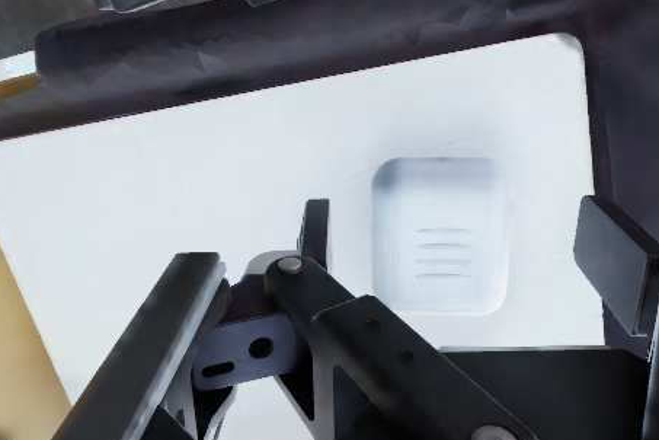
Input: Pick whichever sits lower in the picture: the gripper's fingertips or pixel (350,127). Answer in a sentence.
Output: In the picture, the gripper's fingertips appear lower than pixel (350,127).
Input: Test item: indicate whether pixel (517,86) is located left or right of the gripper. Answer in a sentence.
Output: I'm going with right.
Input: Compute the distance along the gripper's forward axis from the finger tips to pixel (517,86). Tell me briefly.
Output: 1.2 cm forward.
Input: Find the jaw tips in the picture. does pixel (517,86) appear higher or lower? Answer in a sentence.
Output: Pixel (517,86) is higher in the picture.
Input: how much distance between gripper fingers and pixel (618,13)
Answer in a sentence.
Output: I'd put it at 7.5 cm.
